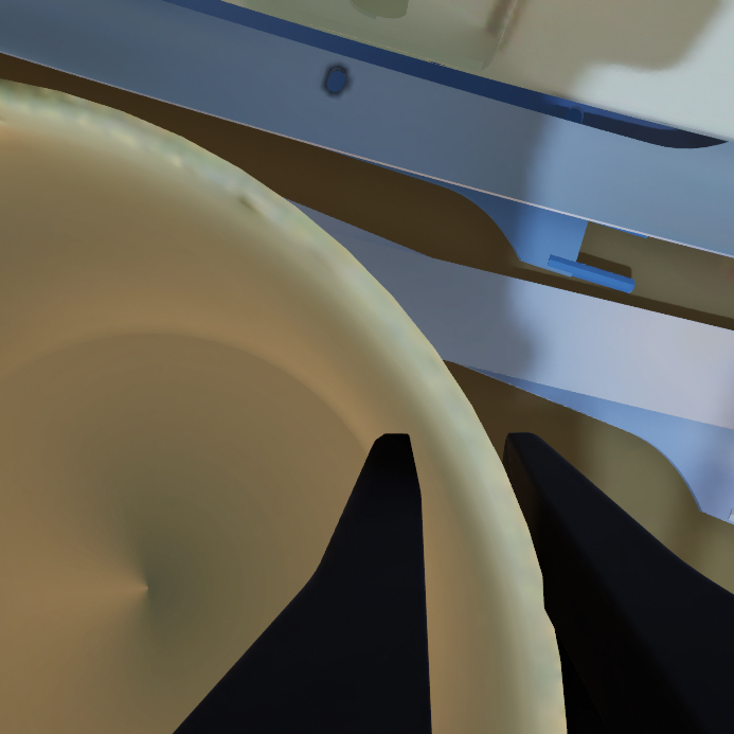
**The distance from the gripper fingertips to the louver strip at (234, 72) is what, in mm? Leave out the unit.**
229

